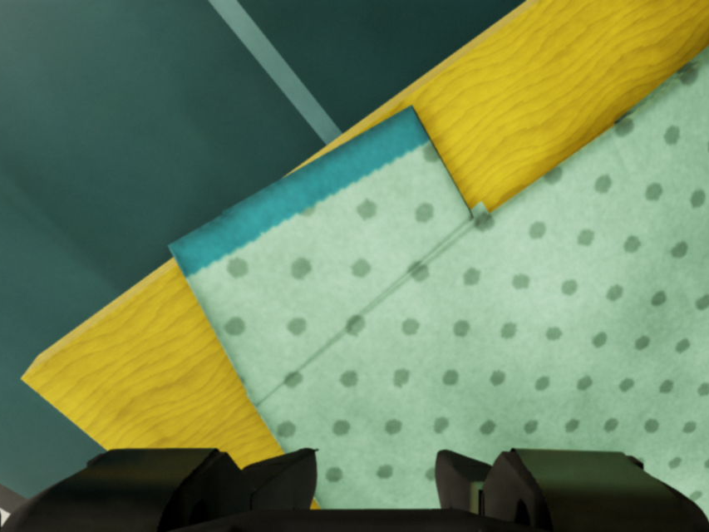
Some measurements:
please estimate depth for the spot at pixel (42,150)
=> About 272 mm.
Between the spot at pixel (260,354) and the spot at pixel (27,58), which is nearer the lens?
=> The spot at pixel (260,354).
In this picture, how far from the camera is the spot at pixel (523,314)?
=> About 247 mm.
How far away from the viewer does the spot at pixel (164,4) sit?
=> About 264 mm.
How far off is the spot at pixel (542,312) from whoever took this picture?
=> About 250 mm.
What is the distance between the camera and the spot at pixel (665,164)?
=> About 231 mm.
Estimate the real-world distance between the spot at pixel (27,58) and the spot at pixel (542,312).
=> About 279 mm.
